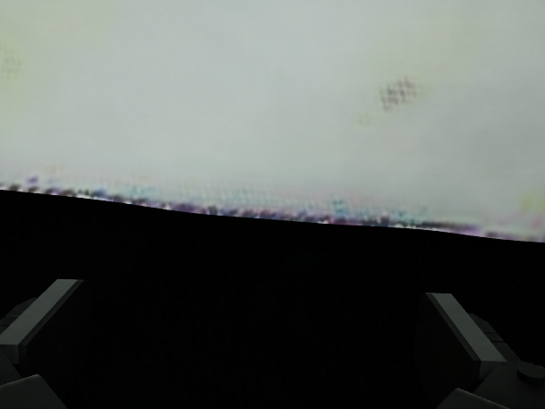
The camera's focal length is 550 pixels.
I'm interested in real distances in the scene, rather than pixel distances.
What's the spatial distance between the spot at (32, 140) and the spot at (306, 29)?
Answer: about 8.5 centimetres
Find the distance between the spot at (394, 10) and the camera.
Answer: about 15.7 centimetres
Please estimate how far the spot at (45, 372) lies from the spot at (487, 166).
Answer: about 13.0 centimetres
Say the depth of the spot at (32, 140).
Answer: about 15.9 centimetres
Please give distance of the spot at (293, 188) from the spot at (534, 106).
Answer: about 7.5 centimetres
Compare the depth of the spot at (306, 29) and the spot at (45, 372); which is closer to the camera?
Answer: the spot at (45, 372)
